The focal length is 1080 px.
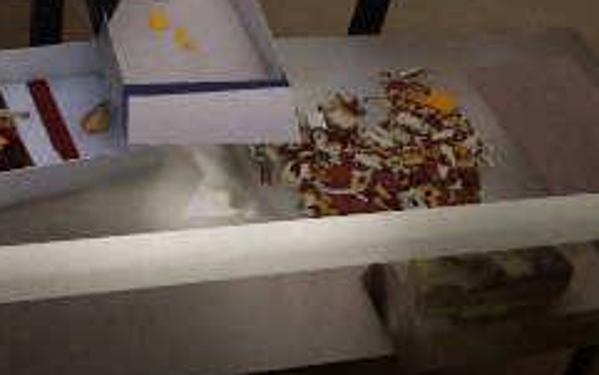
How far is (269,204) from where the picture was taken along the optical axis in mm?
1440

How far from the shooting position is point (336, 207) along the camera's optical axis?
1438mm

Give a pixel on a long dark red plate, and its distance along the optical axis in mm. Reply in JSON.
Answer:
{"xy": [68, 152], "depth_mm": 1417}

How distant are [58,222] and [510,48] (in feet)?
2.775

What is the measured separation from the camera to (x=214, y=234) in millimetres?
972

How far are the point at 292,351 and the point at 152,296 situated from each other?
17.9 centimetres

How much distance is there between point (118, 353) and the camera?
1.220 m

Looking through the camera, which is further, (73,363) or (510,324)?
(510,324)

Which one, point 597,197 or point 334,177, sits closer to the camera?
point 597,197

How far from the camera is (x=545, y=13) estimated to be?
110.74 inches

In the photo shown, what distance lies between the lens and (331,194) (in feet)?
4.745

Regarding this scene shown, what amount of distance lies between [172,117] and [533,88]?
2.377 ft

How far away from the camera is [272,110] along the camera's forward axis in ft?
4.198

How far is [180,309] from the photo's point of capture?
50.58 inches

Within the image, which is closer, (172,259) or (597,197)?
(172,259)

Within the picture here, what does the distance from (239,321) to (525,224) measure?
15.19 inches

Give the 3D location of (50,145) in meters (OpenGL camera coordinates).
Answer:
(-0.330, 0.056, -1.427)

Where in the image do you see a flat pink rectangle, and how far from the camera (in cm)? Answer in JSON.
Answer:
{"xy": [535, 95], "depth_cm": 173.1}

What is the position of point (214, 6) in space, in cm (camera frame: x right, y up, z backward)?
(-11.5, 24.5, -147.0)

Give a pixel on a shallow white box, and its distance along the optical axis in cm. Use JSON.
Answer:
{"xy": [234, 98], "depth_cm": 125.1}
